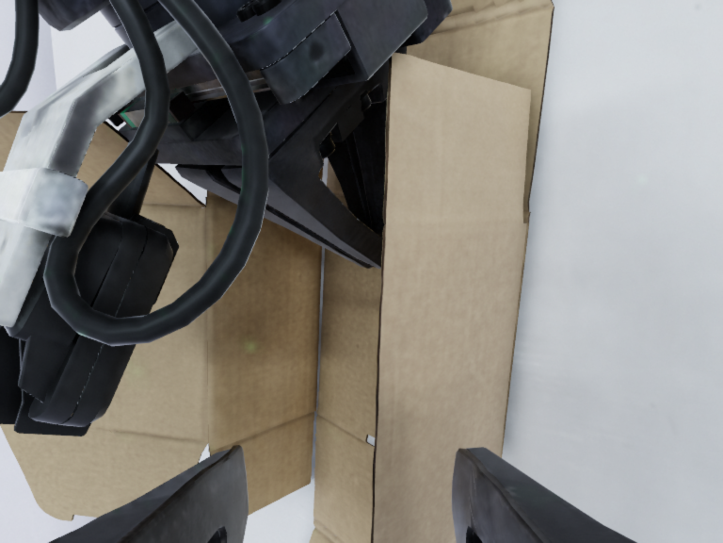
**Tell me if the surface at (208, 512) is farther away than the surface at (609, 153). (yes/no)**
no

**Tell me if the surface at (628, 59) is farther away than the surface at (555, 319). (yes/no)**
no

**Range to the surface at (617, 15)?**
126 millimeters

**Is the surface at (552, 72) less than 110 millimeters from the camera? (yes/no)**
no

**Tell me how far it is between the surface at (617, 15) and the surface at (555, 319).**
87 millimeters

**What's the spatial distance between the surface at (430, 512) and the surface at (208, 512)?**
94 millimeters

